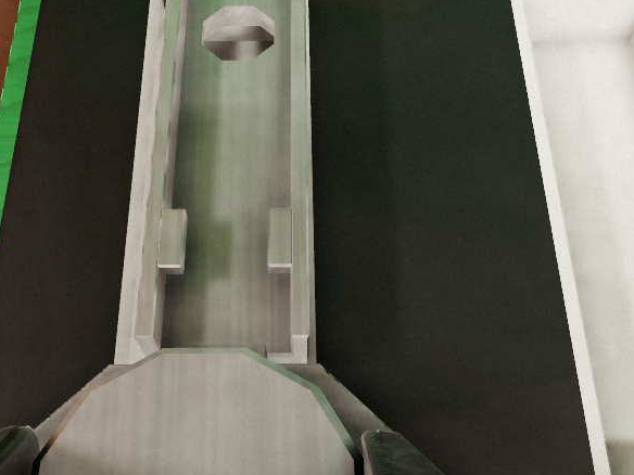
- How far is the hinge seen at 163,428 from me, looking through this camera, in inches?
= 3.1
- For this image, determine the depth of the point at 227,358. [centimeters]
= 8.3
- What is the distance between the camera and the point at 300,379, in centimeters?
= 8.4
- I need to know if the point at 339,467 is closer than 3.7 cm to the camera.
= No.
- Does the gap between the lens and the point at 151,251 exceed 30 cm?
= No.
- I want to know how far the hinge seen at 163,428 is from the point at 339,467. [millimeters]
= 17
